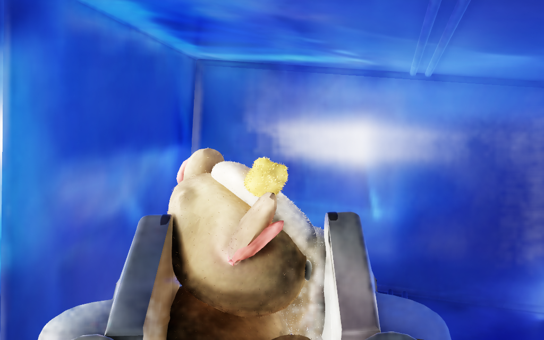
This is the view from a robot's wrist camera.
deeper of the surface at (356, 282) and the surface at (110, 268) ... the surface at (110, 268)
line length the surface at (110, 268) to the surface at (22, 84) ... 0.077 m
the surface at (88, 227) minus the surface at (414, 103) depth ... -0.059 m
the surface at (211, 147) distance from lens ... 0.258 m
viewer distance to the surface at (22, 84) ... 0.141 m
